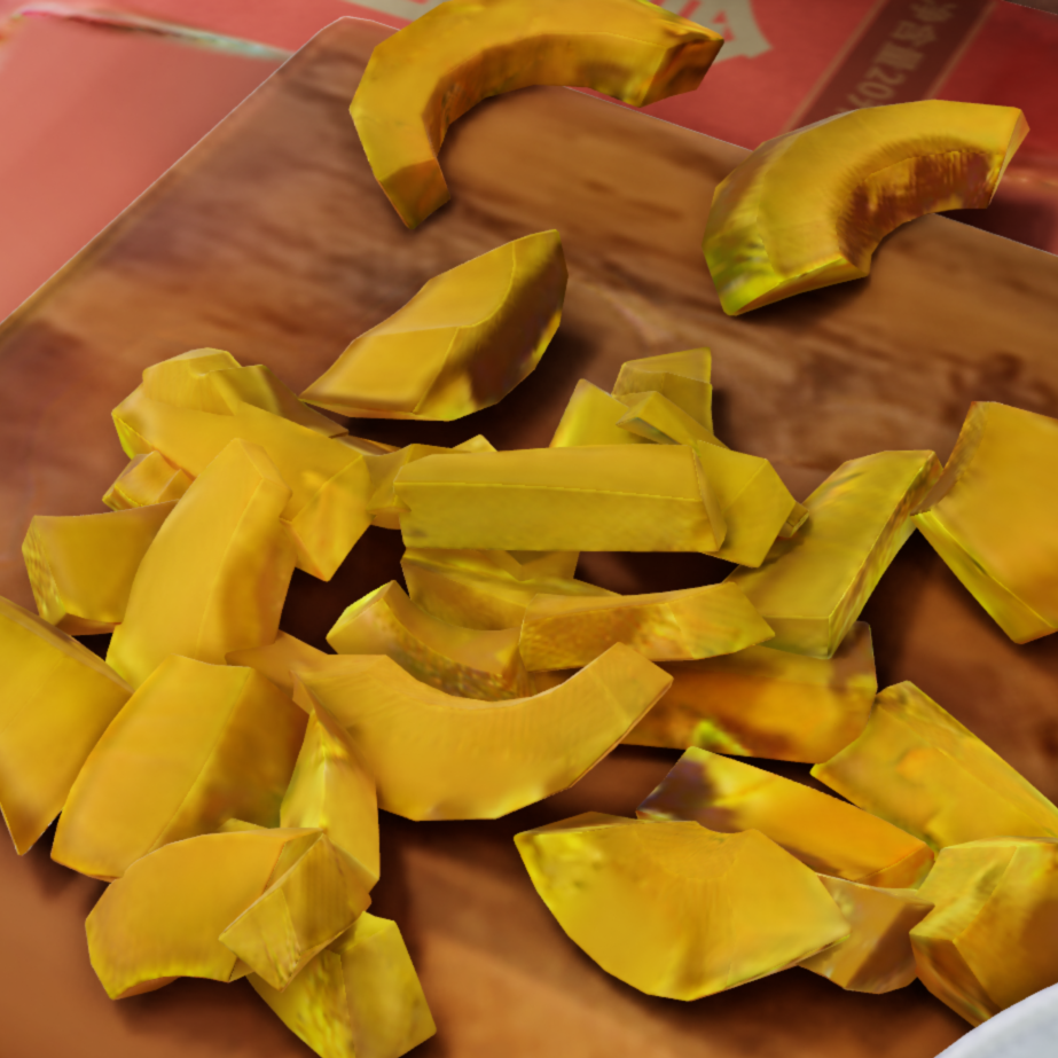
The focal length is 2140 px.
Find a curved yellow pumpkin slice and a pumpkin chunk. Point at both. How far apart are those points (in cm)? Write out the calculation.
Curved yellow pumpkin slice: pixel (645, 46), depth ≈ 49.5 cm
Pumpkin chunk: pixel (472, 320), depth ≈ 42.0 cm
Offset across the image ≈ 8.4 cm
Depth offset = 49.5 - 42.0 = 7.5 cm
Straight-line distance = √(offset across the image² + depth offset²) = √(8.4² + 7.5²) = 11.3 cm
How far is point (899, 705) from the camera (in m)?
0.37
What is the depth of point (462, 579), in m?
0.39
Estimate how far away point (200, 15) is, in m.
0.57
